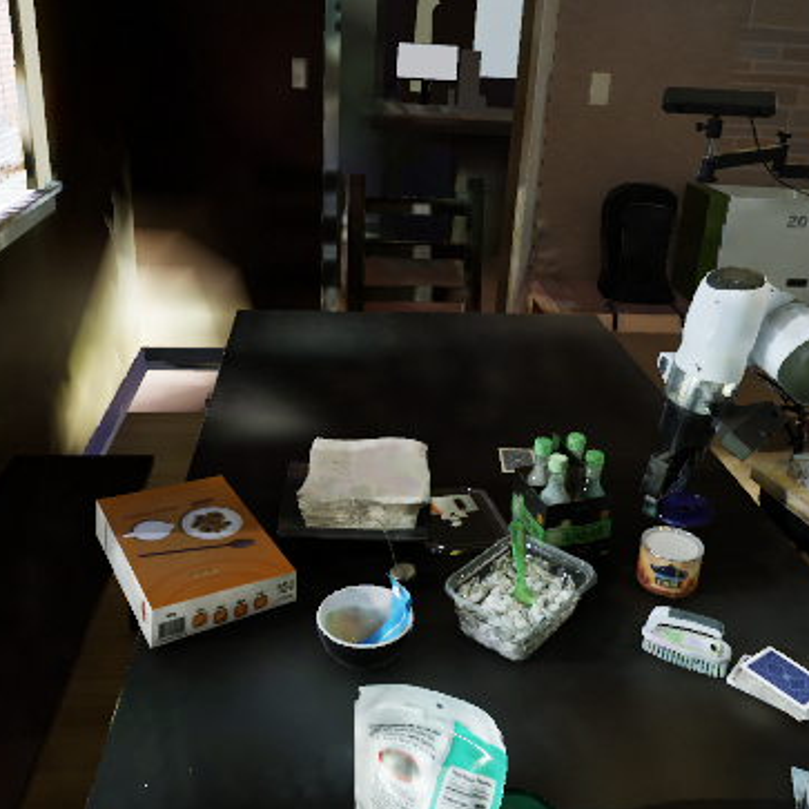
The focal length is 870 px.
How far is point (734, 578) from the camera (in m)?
1.26
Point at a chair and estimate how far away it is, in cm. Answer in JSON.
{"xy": [475, 239], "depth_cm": 258.5}
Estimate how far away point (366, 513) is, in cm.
125.8
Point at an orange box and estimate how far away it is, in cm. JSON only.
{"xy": [181, 556], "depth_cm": 115.2}
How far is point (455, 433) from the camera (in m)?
1.65
